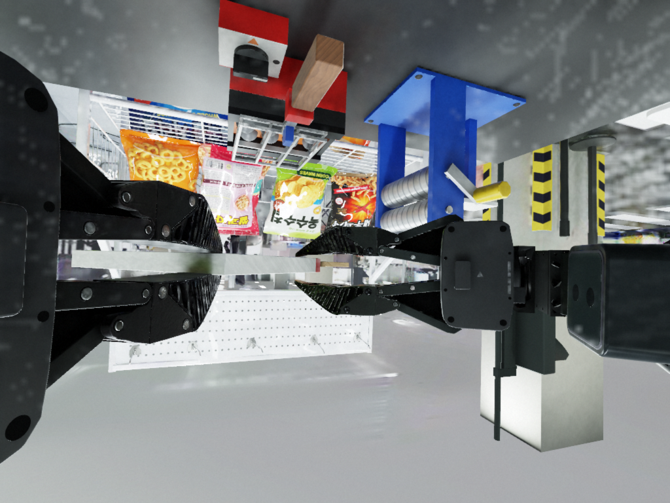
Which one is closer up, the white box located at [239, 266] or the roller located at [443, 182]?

the white box

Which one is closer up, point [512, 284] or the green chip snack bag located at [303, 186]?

point [512, 284]

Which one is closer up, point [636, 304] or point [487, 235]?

point [636, 304]

